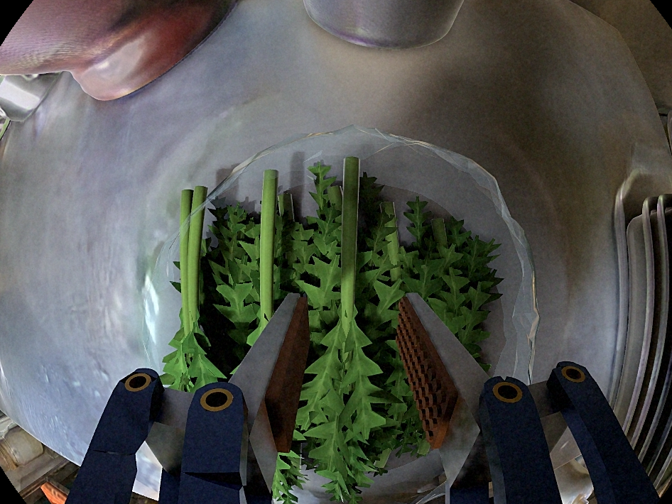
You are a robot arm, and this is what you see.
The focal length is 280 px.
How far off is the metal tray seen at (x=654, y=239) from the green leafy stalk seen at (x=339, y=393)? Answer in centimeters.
29.0 centimeters
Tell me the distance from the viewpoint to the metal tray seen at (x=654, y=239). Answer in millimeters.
124 millimeters
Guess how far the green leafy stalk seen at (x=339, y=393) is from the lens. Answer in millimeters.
130 millimeters
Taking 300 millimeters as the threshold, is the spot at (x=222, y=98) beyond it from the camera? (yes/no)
no
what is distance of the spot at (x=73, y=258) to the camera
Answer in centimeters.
17.1 centimeters
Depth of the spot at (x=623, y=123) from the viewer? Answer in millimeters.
169 millimeters
